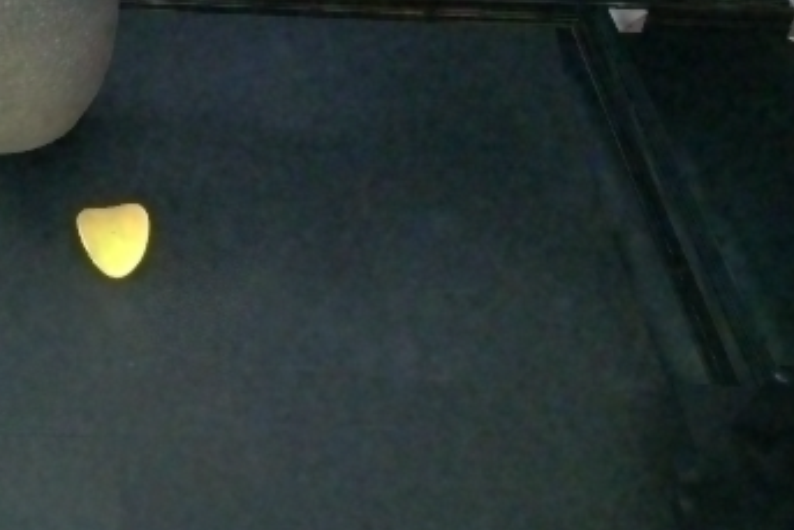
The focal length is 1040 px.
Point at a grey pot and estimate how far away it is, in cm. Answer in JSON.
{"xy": [24, 45], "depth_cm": 45.5}
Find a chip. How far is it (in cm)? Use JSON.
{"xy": [114, 255], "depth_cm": 51.1}
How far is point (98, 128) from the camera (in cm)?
60.0
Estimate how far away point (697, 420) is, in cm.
40.5
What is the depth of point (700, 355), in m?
0.48
